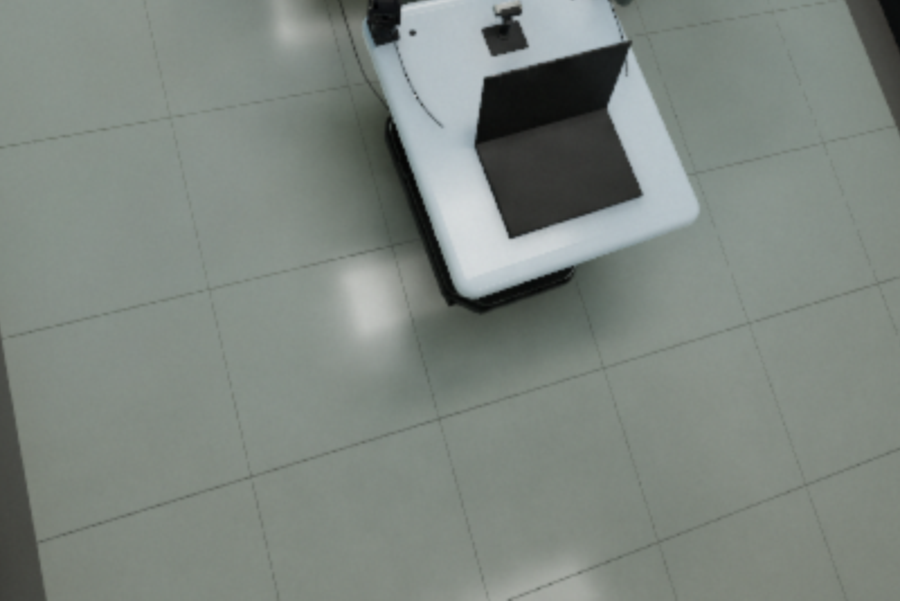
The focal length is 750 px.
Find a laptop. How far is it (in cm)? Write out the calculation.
Pixel: (545, 127)
Edge pixels: (544, 61), (584, 216)
Size in the image = sqrt((584 - 544)**2 + (216 - 61)**2) = 160 px
Actual size ~ 40.8 cm
Distance = focal length * actual size / size in the image = 750 * 40.8 / 160 = 191.2 cm
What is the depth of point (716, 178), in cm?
289.0
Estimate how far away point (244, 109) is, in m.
2.552
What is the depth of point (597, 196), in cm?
190.7
